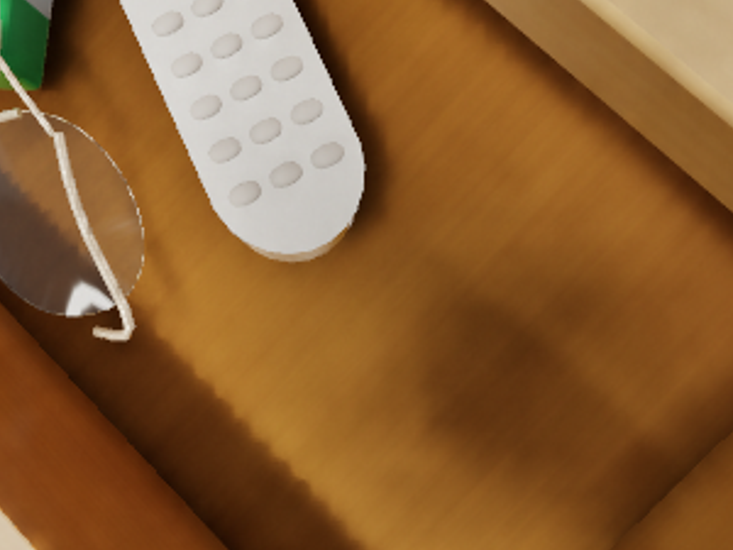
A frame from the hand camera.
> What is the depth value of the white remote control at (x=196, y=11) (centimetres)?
Approximately 14.3 cm
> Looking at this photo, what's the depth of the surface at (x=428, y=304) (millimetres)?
Approximately 169 mm
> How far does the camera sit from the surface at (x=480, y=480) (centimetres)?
Approximately 16.7 cm
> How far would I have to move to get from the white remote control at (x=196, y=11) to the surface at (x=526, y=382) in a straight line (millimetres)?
Approximately 129 mm
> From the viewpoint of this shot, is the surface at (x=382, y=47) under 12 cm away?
No
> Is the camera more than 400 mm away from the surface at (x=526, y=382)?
No
